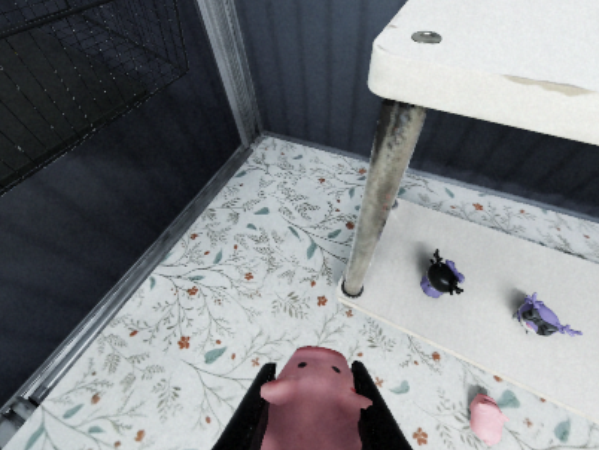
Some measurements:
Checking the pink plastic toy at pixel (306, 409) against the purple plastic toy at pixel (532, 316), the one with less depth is the pink plastic toy.
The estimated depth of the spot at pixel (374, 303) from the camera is 0.31 meters.
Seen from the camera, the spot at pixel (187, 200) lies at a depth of 0.57 meters.
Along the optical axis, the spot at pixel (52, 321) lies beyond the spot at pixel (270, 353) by 0.07 meters.
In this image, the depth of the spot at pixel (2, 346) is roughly 0.37 meters.
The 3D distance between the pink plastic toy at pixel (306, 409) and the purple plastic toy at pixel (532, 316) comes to 0.31 meters.
